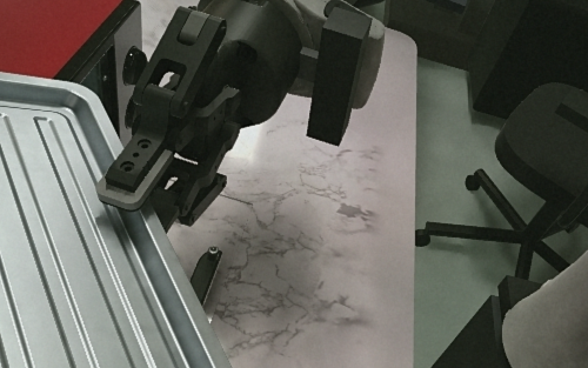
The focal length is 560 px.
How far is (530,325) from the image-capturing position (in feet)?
1.773

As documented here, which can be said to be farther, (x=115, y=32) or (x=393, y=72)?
(x=393, y=72)

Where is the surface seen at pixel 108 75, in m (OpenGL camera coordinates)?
(-0.170, 0.099, -0.537)

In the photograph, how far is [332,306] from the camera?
58.0 centimetres

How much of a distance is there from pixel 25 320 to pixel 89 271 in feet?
0.123

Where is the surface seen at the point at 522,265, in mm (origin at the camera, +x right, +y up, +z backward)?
(650, -230, -1540)

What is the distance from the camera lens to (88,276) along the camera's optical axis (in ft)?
0.823

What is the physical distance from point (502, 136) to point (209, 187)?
111.9cm

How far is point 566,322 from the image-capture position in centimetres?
49.7

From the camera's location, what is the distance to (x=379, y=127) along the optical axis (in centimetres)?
80.9

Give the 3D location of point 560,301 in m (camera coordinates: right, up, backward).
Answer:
(0.252, -0.111, -0.508)

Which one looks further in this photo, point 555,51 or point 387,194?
point 555,51

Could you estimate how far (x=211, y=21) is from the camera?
0.293 m

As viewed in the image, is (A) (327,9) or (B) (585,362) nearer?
(A) (327,9)

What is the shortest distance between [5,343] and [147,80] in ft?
0.438

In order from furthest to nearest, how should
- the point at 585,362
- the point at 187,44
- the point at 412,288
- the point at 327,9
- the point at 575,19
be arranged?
the point at 575,19, the point at 412,288, the point at 585,362, the point at 327,9, the point at 187,44

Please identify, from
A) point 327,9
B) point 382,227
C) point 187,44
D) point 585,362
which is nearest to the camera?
point 187,44

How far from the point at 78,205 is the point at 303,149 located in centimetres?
47.8

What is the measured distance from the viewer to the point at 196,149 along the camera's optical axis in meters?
0.334

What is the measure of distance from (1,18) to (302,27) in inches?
10.79

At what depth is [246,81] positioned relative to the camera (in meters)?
0.356

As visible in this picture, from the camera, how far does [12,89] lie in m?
0.315

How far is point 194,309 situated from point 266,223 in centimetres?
38.8
